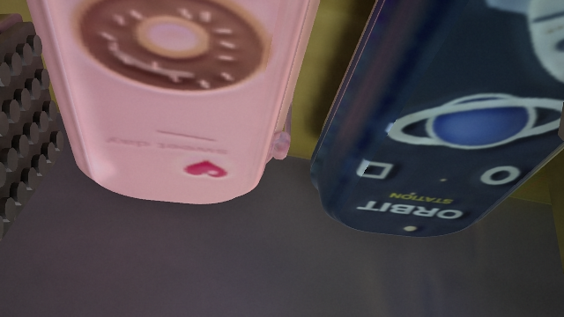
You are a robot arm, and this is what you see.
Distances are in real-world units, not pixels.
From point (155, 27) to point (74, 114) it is 52 millimeters.
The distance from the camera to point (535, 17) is 142 millimeters.
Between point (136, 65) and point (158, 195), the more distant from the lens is point (158, 195).
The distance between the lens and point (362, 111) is 193 millimeters.
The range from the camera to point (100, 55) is 162 millimeters.
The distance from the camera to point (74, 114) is 188 millimeters.
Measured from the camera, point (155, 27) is 152 millimeters away.
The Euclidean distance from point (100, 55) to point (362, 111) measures 79 millimeters.
